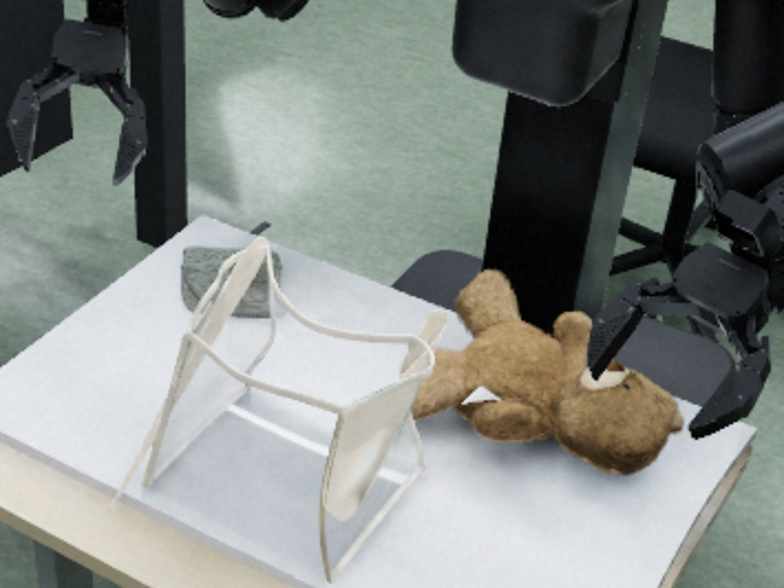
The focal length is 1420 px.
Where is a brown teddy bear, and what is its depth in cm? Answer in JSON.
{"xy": [500, 396], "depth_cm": 158.8}
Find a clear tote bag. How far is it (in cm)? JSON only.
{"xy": [277, 476], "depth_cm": 142.0}
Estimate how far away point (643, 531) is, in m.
1.548
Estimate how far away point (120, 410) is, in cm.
166.2
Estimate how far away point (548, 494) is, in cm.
158.7
